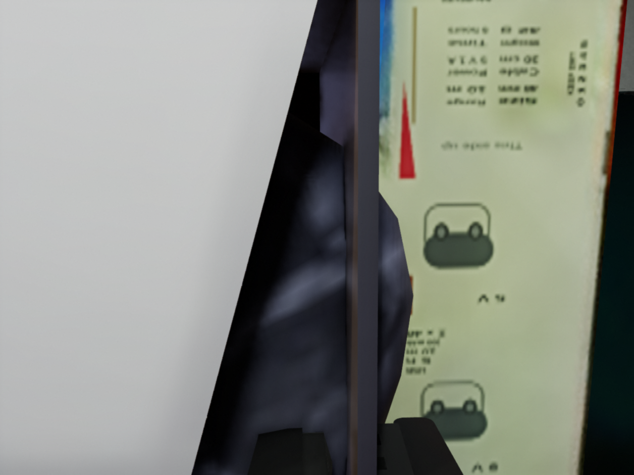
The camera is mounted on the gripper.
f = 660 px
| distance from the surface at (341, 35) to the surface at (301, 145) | 1.2 centimetres |
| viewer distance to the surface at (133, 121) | 4.3 centimetres |
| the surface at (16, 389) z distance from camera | 4.7 centimetres |
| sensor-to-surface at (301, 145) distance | 5.9 centimetres |
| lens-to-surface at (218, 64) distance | 4.3 centimetres |
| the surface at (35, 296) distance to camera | 4.6 centimetres |
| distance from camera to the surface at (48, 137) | 4.4 centimetres |
